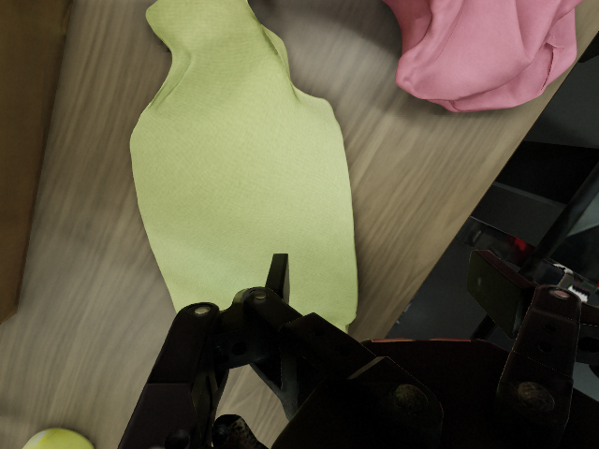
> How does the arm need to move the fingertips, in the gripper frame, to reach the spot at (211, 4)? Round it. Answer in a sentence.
Reaching the spot at (211, 4) means the fingers travel 0.10 m to the left, 0.14 m up and 0.10 m forward.
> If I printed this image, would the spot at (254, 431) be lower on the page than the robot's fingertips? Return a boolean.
True.
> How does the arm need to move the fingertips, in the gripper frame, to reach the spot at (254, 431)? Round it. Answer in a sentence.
Reaching the spot at (254, 431) means the fingers travel 0.09 m to the left, 0.28 m down and 0.12 m forward.
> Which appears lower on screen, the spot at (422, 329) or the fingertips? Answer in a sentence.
In the image, the spot at (422, 329) appears lower than the fingertips.
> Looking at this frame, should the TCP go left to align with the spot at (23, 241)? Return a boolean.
true
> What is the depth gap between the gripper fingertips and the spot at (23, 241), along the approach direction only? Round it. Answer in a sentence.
The spot at (23, 241) lies ahead of the gripper tips, along the gripper axis, by 0.11 m.
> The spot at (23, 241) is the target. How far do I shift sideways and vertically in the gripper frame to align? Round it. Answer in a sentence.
It's 0.29 m to the left and 0.04 m down in the gripper's frame.
